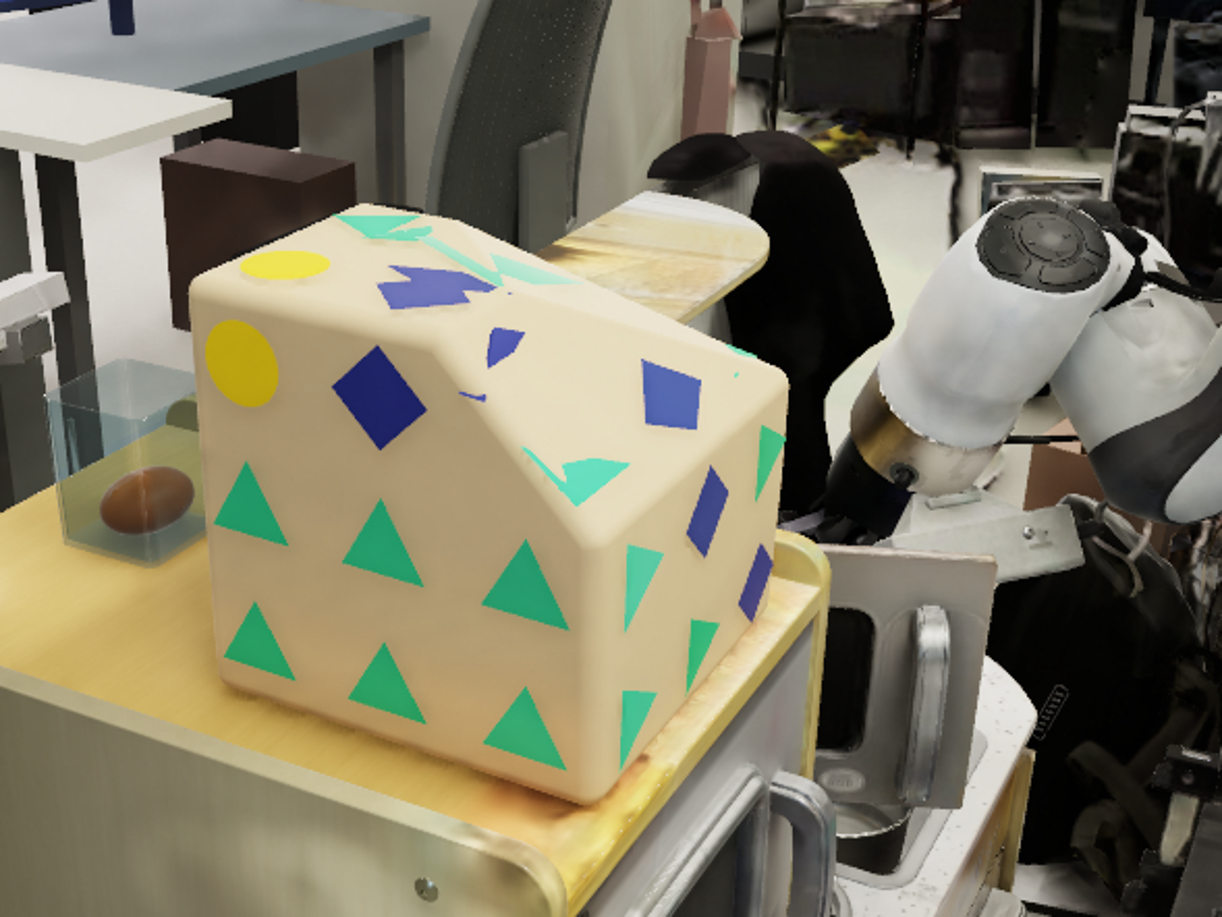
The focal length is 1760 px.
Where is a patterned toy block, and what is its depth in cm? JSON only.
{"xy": [528, 594], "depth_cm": 62.5}
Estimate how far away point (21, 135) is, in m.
2.461
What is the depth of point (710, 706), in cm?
72.5
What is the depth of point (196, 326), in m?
0.658
